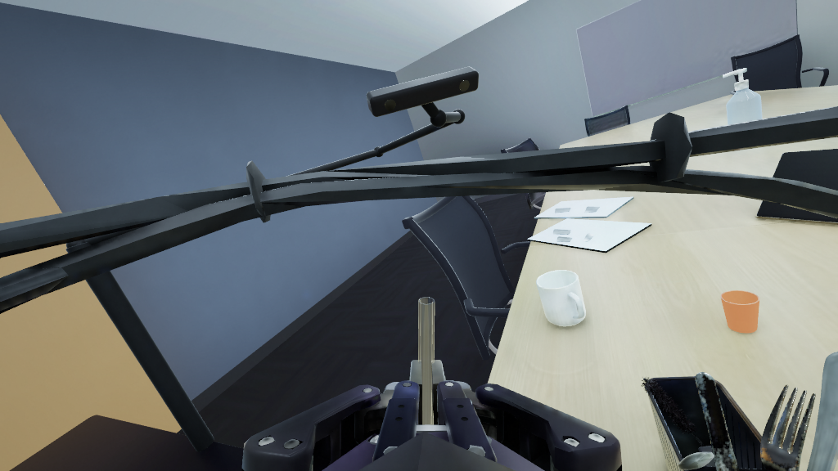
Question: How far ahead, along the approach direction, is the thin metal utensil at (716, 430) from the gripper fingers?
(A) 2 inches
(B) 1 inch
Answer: (A)

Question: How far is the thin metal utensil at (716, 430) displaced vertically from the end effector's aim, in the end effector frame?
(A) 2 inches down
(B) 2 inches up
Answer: (A)

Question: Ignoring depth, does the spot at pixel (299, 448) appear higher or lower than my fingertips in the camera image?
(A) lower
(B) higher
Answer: (A)

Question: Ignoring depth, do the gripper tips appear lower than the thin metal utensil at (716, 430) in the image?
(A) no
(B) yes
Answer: (A)

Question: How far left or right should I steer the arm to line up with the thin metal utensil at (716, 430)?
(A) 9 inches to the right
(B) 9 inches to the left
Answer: (A)

